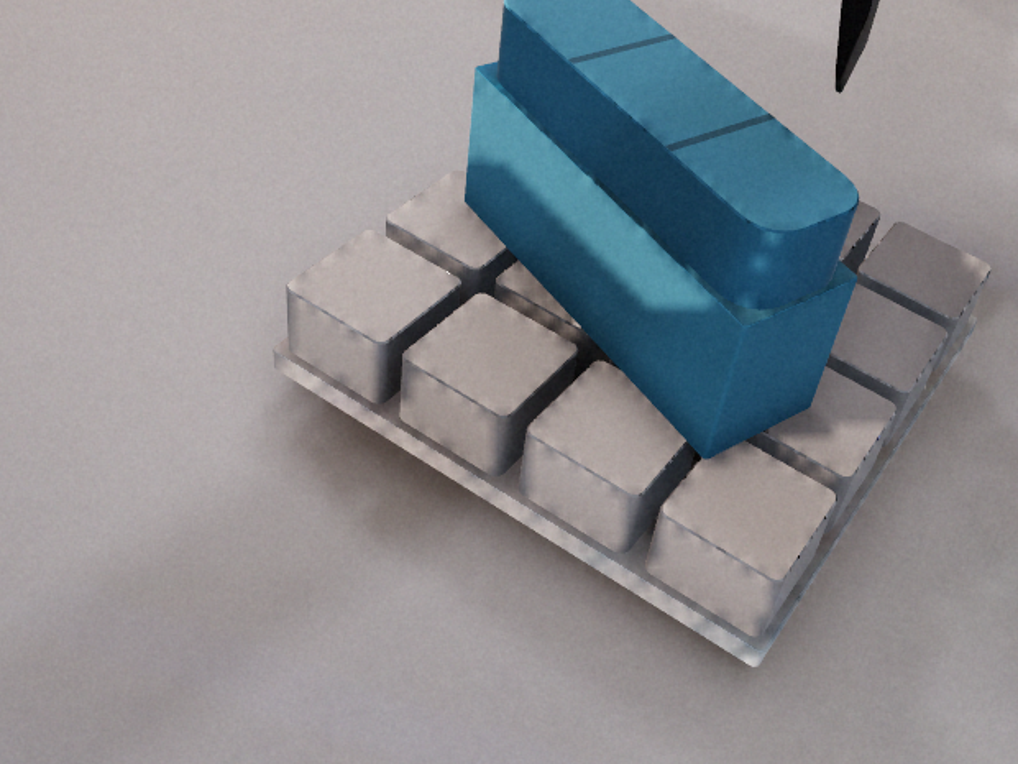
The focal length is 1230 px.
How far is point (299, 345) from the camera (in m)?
0.273
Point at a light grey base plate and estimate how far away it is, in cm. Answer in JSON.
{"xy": [455, 373], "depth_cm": 25.5}
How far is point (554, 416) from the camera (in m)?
0.251
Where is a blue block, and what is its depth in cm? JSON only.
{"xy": [677, 229], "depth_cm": 23.4}
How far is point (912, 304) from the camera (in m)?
0.302
